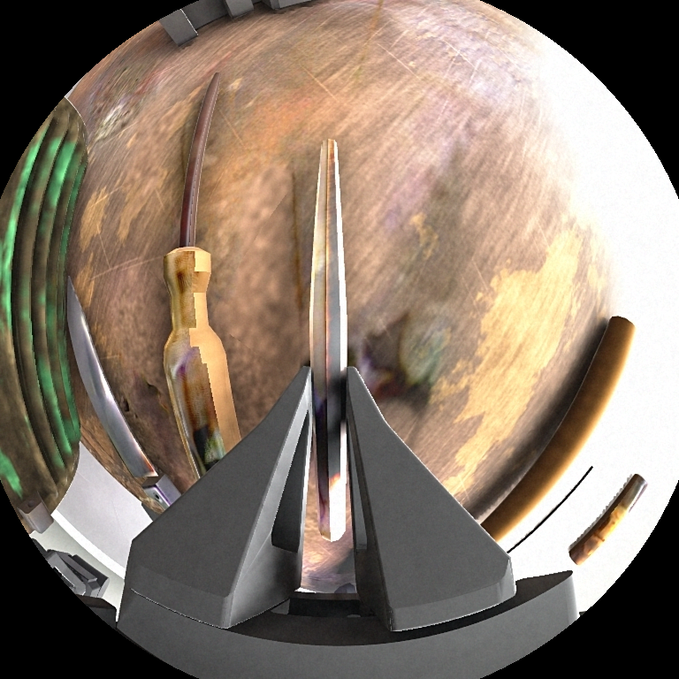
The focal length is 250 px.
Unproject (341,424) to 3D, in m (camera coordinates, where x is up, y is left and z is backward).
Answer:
(-0.031, -0.001, -0.088)

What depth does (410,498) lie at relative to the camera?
0.114ft

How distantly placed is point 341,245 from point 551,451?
159 mm

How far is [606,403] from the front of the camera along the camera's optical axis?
84mm

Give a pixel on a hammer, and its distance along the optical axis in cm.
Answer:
(614, 342), 8.7 cm

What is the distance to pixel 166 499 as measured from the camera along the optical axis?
11.0 cm

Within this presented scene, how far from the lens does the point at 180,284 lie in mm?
80

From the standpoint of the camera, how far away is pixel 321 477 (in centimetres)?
9.0

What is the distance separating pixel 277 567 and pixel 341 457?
0.06 metres

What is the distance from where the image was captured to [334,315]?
0.268 feet

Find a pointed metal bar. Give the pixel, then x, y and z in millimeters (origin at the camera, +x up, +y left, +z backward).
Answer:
(325,322), at (6, 4, -81)

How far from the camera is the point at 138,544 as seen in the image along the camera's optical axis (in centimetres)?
2.0

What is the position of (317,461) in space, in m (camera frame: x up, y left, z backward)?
(-0.047, 0.008, -0.090)

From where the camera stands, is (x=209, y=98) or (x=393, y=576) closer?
(x=393, y=576)

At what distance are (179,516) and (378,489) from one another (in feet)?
0.11

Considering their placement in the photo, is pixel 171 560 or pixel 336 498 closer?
pixel 171 560

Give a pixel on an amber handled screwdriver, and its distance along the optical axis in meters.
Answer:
(188, 268), 0.080 meters

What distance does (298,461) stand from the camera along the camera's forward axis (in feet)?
0.24

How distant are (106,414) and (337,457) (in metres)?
0.15

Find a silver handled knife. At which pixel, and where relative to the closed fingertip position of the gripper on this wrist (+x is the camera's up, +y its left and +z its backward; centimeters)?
(135, 464), offset (-6.7, 12.9, -2.1)

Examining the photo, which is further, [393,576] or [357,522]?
[357,522]

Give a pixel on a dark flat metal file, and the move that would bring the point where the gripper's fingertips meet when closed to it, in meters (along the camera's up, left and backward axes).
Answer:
(548, 522), offset (-0.154, -0.197, -0.039)
